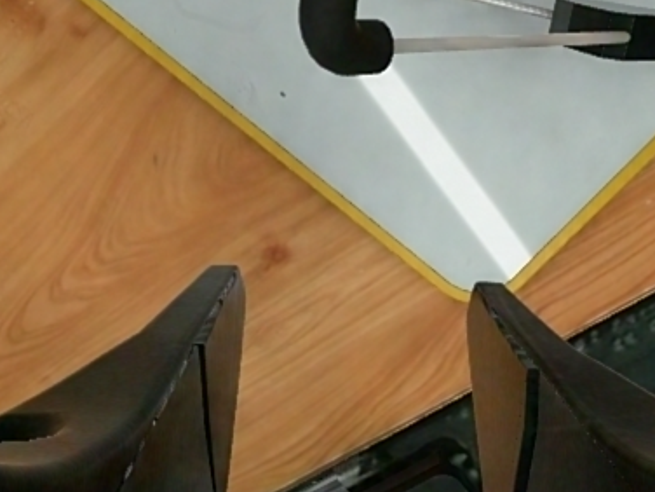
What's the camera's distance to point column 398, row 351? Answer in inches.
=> 15.8
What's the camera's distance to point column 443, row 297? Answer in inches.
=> 15.2
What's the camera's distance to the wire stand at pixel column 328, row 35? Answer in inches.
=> 5.9
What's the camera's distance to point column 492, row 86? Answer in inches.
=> 13.4
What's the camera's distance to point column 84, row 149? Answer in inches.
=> 15.7
